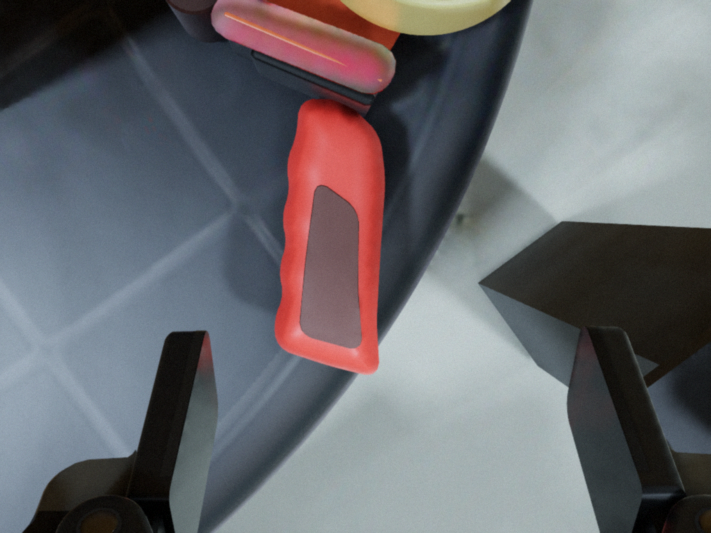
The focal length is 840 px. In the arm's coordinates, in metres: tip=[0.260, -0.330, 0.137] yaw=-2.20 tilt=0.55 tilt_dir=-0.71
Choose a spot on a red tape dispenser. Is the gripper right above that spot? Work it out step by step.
Red tape dispenser: at (323, 234)
Spot straight below the gripper: (354, 277)
Gap right in the image ≈ -0.012 m
Gap up in the image ≈ 0.016 m
Image right, in the arm's axes = (cos(yaw), sin(yaw)) = (cos(-2.20), sin(-2.20)) = (-0.589, -0.808)
Image up, in the arm's axes = (-sin(yaw), cos(yaw)) = (0.808, -0.589)
Move = gap right × image right + gap up × image up = -0.012 × (-0.589, -0.808) + 0.016 × (0.808, -0.589) = (0.020, 0.000) m
New position = tip + move = (0.260, -0.330) + (0.020, 0.000) = (0.280, -0.330) m
Distance to move = √(0.020² + 0.000²) = 0.02000 m
Lined up (within 0.02 m)? 0.02000 ≥ 0.02, so no
